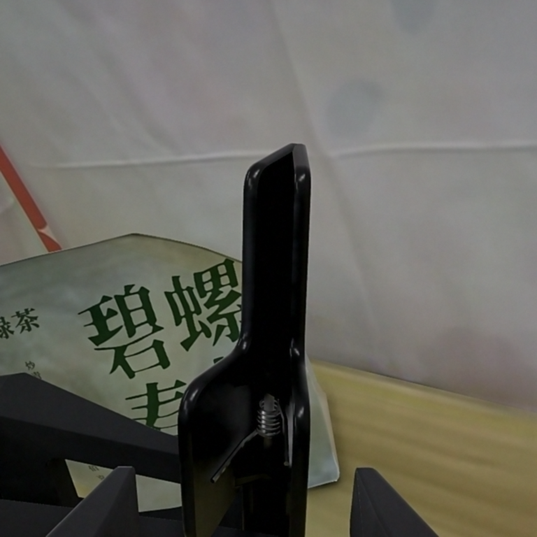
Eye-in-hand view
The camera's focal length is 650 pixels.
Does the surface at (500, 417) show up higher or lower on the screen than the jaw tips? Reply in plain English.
The surface at (500, 417) is higher in the picture.
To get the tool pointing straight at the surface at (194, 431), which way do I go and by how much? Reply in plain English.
That's 8 millimetres to the left and 9 millimetres up.
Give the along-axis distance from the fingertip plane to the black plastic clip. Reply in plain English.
Still 17 millimetres.
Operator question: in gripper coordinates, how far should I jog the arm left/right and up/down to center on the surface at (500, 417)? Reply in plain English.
Aligning the claw with the surface at (500, 417) in the gripper's own frame takes 153 millimetres to the right and 176 millimetres down.
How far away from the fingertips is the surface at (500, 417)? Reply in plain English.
336 millimetres, roughly.
